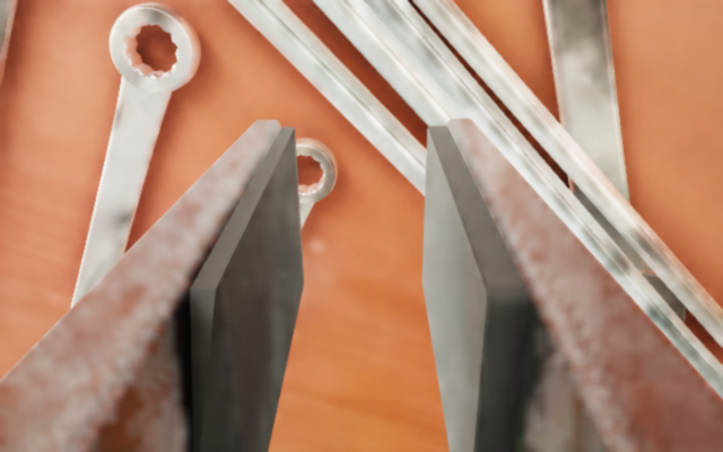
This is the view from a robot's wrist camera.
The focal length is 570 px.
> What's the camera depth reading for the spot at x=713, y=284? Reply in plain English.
Somewhere near 14.7 centimetres.
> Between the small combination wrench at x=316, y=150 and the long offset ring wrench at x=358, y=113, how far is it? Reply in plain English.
approx 1.9 centimetres
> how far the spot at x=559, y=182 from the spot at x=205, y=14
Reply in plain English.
Best guess: 8.4 centimetres.
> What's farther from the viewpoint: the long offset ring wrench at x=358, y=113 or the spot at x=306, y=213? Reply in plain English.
the spot at x=306, y=213
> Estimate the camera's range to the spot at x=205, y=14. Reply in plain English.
The depth is 12.2 centimetres.
